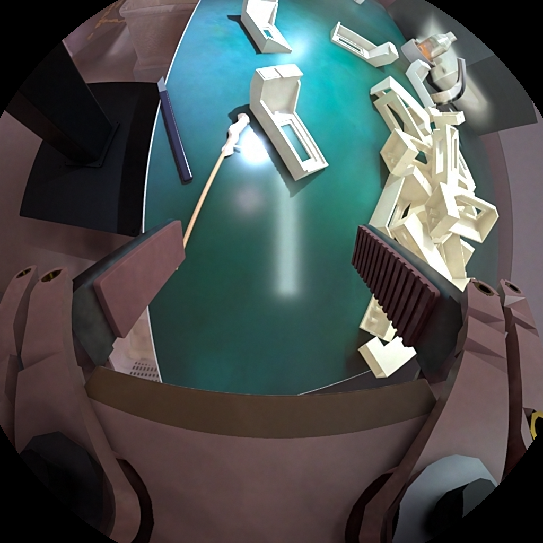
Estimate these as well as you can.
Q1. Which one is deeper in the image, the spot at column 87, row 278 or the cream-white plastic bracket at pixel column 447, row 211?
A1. The cream-white plastic bracket at pixel column 447, row 211

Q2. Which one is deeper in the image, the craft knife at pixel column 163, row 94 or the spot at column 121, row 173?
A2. The spot at column 121, row 173

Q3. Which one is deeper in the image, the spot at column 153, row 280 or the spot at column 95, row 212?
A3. The spot at column 95, row 212

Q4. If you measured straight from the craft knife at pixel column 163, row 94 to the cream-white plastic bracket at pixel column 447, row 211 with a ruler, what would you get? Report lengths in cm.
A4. 33.1 cm

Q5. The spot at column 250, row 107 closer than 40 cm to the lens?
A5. Yes

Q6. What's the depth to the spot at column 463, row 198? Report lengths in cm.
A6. 18.4 cm

